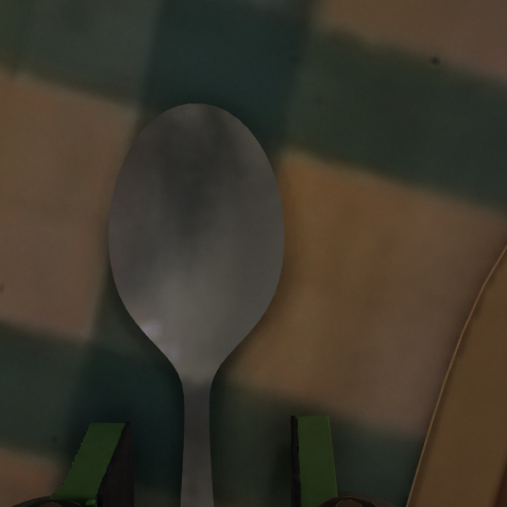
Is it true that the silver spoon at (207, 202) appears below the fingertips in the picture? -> No.
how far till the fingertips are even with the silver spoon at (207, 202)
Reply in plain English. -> Around 0.6 cm to go.
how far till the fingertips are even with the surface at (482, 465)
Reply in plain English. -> Around 0.5 cm to go.
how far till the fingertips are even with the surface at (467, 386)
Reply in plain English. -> Around 0.6 cm to go.
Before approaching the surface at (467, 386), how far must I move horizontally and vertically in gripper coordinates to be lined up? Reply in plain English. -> Aligning the claw with the surface at (467, 386) in the gripper frame takes 5.9 cm to the right and 1.9 cm up.
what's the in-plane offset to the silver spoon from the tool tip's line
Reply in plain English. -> It needs 0.1 cm to the left and 6.1 cm up.
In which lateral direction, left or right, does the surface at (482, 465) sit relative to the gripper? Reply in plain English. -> The surface at (482, 465)? right.
